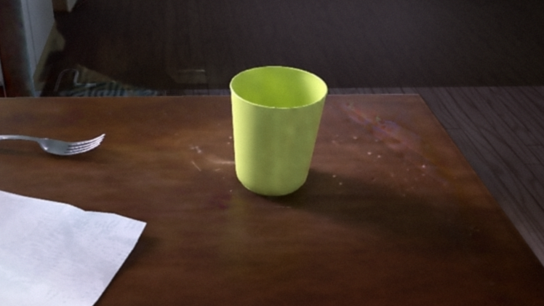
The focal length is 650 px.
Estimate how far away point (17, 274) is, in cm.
45.4
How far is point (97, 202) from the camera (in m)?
0.531
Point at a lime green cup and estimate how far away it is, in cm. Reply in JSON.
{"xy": [276, 131], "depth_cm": 49.0}
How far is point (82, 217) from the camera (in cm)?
49.1
